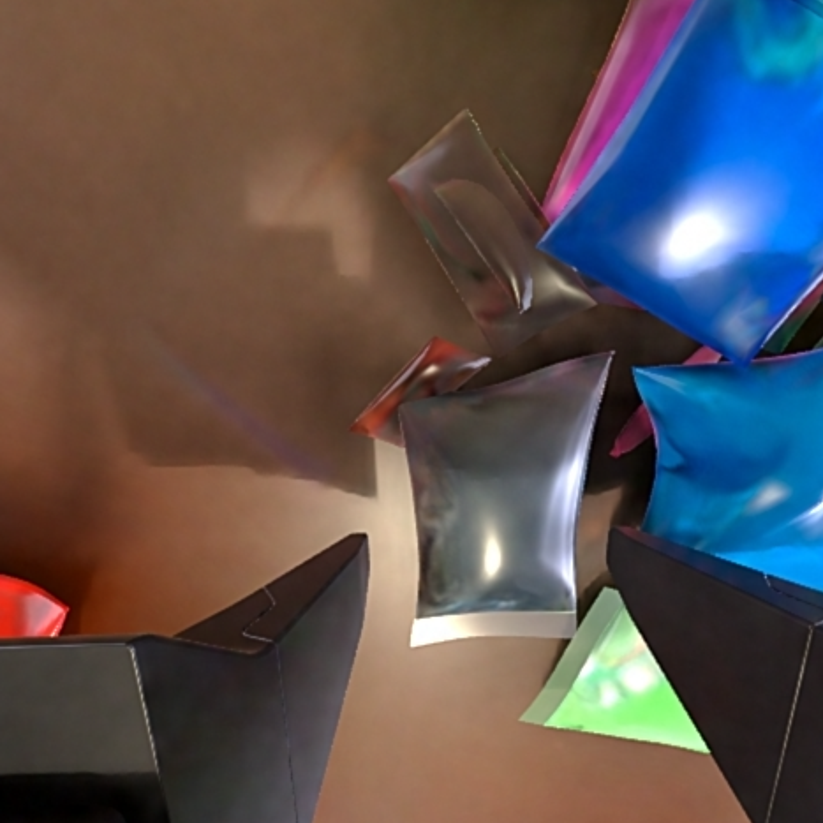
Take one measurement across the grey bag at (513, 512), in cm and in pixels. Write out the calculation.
Actual size ≈ 6.8 cm
Endpoints: (506, 380), (520, 635)
Size in pixels = sqrt((520 - 506)^2 + (635 - 380)^2) = 255 px
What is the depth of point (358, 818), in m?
0.158
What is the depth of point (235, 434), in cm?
12.0
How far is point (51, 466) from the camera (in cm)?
12.1
